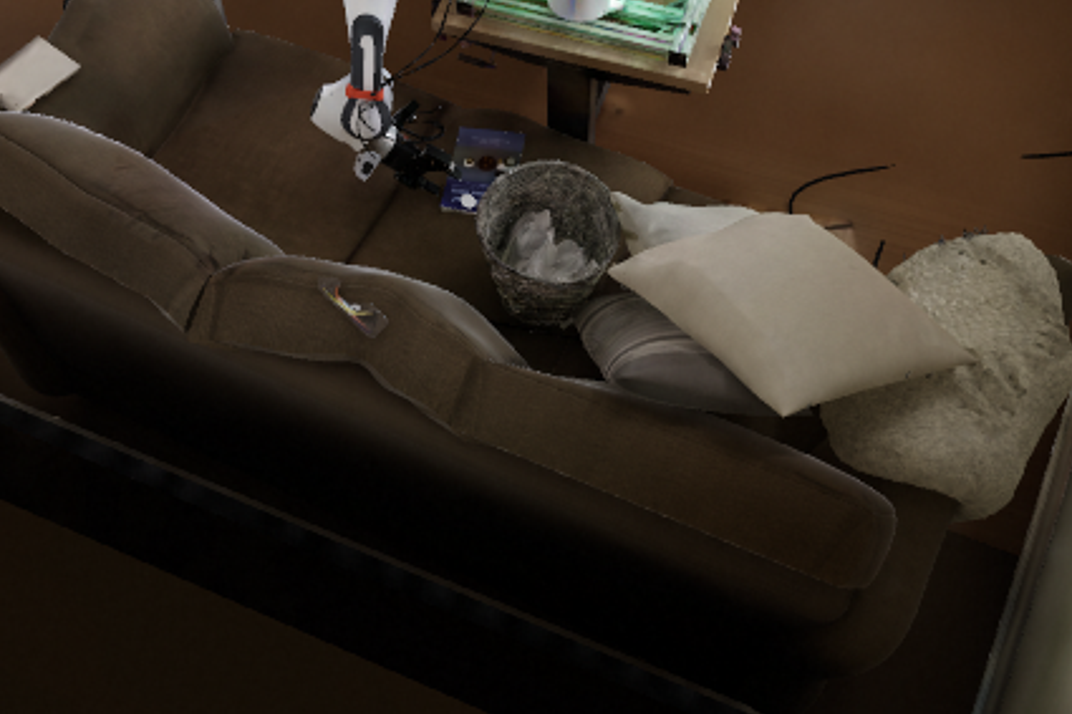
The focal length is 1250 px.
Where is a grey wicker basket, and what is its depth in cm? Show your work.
Position in the image: (594, 208)
Edge pixels: (527, 164), (574, 307)
Apparent span = sqrt((574 - 527)**2 + (307 - 164)**2) = 151 px
Physical span ~ 29.9 cm
Depth = focal length * physical span / apparent span = 1250 * 29.9 / 151 = 247.5 cm
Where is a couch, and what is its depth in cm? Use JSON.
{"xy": [132, 240], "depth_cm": 224.6}
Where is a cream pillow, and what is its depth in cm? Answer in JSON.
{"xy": [780, 296], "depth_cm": 204.7}
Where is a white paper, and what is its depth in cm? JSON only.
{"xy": [18, 74], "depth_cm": 262.7}
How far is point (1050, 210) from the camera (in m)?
3.270
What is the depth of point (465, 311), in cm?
234.0
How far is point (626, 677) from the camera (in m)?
2.649
